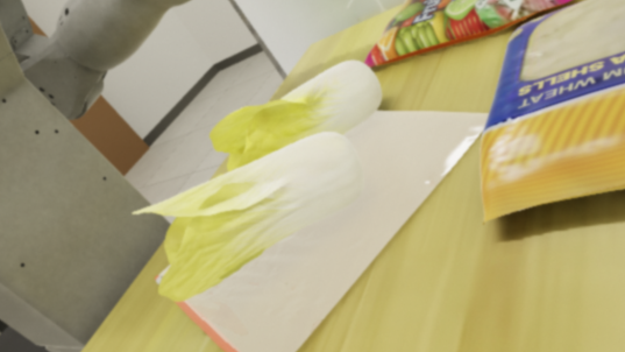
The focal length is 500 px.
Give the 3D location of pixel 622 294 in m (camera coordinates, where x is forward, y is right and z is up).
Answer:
(0.243, 0.155, -0.059)

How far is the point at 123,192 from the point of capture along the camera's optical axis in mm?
641

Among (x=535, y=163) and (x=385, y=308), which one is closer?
(x=535, y=163)

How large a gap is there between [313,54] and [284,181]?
0.515 metres

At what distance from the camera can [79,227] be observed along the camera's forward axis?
0.591 meters

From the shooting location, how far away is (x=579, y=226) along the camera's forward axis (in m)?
0.288

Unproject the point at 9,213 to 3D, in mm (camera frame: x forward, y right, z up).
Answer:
(538, -320, -40)

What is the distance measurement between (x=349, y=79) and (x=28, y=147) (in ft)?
1.192

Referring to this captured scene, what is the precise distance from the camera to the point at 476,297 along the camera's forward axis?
292mm

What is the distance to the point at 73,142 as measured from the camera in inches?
23.81

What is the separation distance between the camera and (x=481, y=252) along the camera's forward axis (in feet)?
1.037

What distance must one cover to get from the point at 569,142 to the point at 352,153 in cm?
17.4

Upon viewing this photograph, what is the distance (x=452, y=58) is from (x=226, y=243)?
329mm

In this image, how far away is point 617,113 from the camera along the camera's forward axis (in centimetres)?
26.8

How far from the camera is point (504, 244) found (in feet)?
1.018

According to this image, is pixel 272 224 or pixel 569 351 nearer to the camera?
pixel 569 351

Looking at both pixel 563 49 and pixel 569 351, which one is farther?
pixel 563 49
